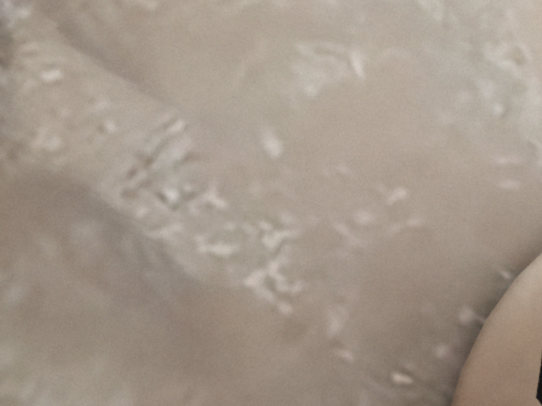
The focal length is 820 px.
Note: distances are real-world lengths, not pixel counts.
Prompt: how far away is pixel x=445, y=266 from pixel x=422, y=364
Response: 0.032 m

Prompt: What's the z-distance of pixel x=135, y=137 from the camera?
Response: 0.251 m

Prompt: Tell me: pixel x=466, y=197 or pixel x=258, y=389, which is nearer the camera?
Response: pixel x=258, y=389

